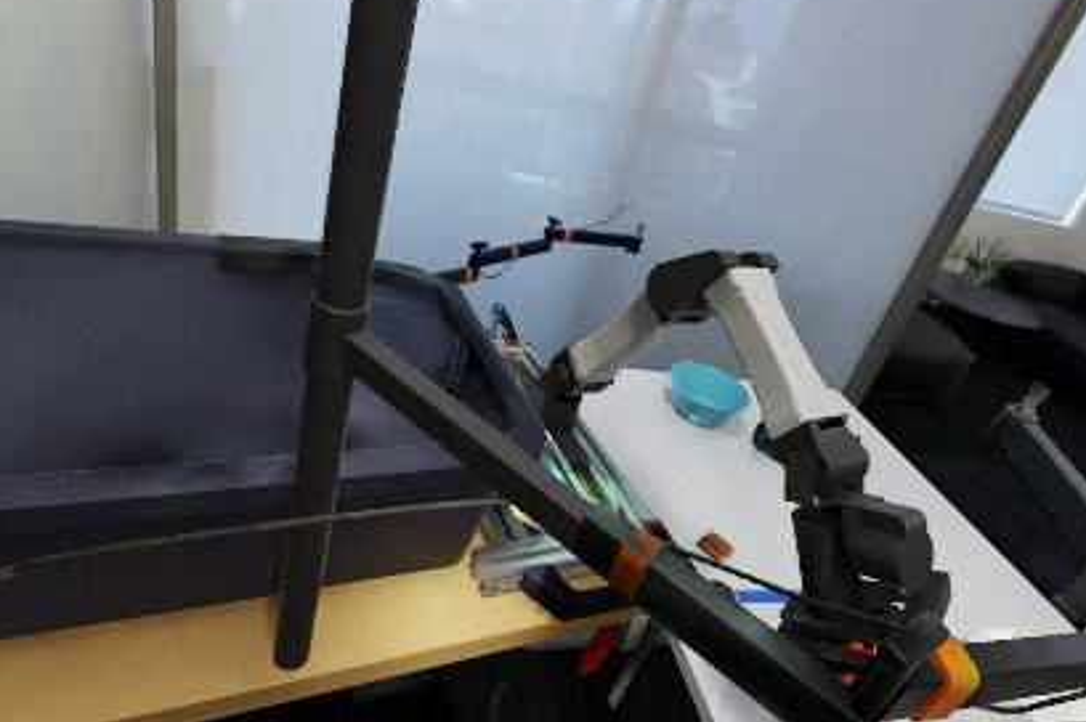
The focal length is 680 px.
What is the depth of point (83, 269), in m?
0.794
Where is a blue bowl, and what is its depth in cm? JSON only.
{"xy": [723, 396], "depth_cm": 145.4}
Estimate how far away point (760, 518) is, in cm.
116.8
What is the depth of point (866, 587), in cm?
65.8
